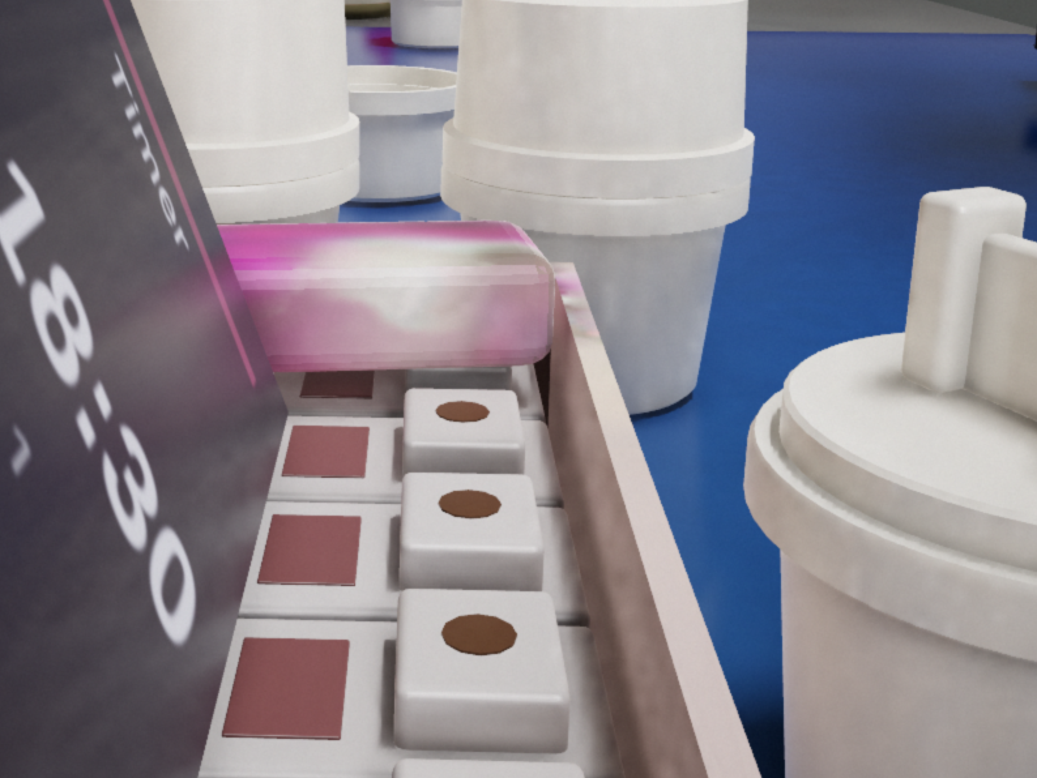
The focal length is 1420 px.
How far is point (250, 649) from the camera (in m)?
0.118
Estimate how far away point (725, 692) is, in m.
0.089
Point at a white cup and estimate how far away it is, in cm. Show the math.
Pixel: (549, 63)
Edges: (455, 86), (745, 86)
Size in the image = 745 - 455 = 290 px
True size ~ 4.5 cm
Depth = focal length * true size / size in the image = 1420 * 4.5 / 290 = 22.0 cm
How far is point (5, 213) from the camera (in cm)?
9.4
